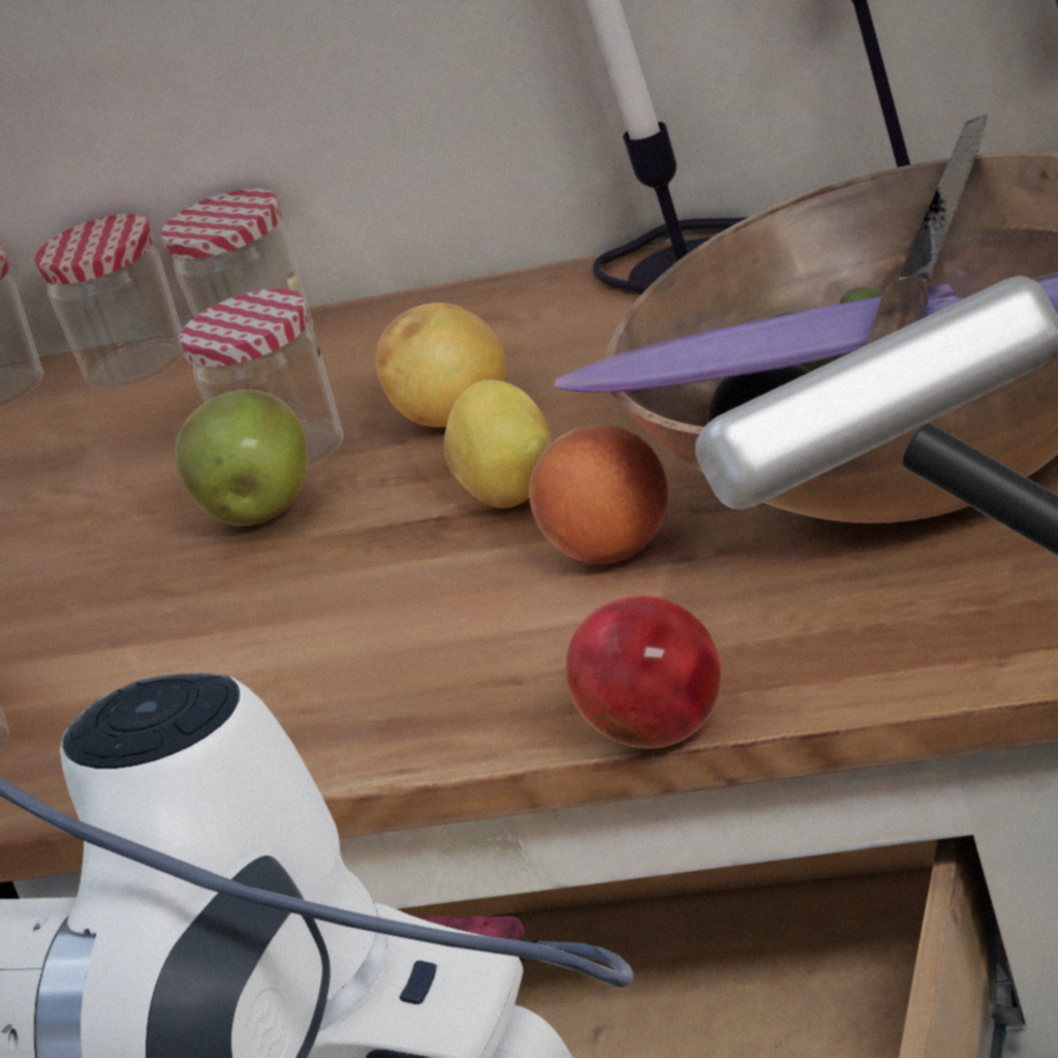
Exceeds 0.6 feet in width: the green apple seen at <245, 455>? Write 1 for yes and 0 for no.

0

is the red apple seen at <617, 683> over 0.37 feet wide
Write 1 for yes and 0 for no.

0

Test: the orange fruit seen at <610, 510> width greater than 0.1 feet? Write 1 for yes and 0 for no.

1

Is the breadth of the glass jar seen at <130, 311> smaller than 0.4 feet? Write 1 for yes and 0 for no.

1

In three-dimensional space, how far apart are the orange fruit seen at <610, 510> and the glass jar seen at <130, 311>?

approximately 1.9 feet

